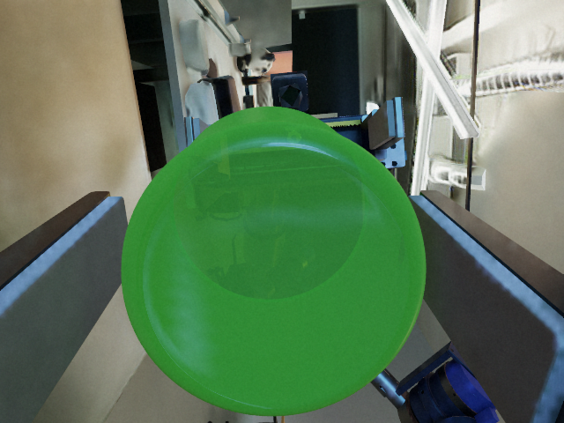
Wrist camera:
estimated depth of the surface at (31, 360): 50 millimeters
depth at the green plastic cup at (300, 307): 68 millimeters
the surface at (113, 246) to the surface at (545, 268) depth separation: 23 millimeters
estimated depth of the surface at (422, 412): 631 millimeters
